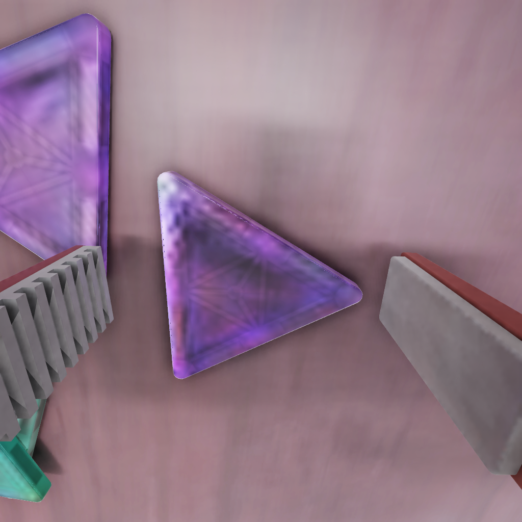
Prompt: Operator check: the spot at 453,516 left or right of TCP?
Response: Right.

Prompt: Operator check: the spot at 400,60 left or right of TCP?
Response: Right.

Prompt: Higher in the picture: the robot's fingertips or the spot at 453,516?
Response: The robot's fingertips.

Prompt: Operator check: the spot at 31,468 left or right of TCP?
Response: Left.

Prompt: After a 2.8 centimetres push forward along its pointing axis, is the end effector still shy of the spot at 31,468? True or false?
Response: False.

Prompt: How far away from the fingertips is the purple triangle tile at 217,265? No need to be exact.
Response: ~2 centimetres.

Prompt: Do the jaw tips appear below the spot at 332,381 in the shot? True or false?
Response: False.

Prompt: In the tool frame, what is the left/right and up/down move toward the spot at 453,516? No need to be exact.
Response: Right 10 centimetres, down 14 centimetres.

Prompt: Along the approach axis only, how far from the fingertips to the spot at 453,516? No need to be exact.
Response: ~2 centimetres.

